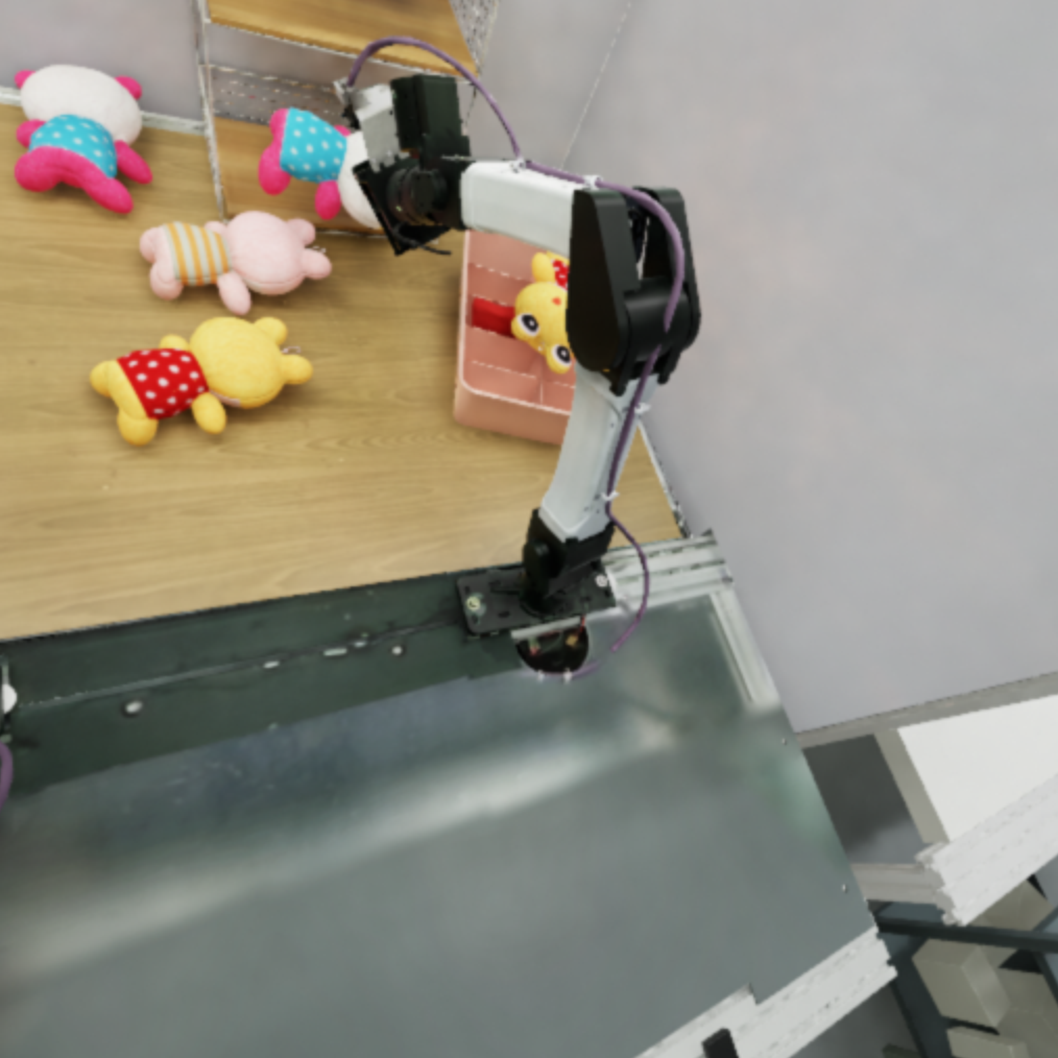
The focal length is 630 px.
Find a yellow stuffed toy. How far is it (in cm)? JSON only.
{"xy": [172, 378], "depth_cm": 65.5}
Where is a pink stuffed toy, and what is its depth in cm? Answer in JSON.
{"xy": [270, 266], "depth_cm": 76.2}
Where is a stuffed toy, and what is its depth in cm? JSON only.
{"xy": [90, 142], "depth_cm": 73.0}
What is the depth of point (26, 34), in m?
0.758
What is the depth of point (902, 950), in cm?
145.8
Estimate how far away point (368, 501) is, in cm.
75.3
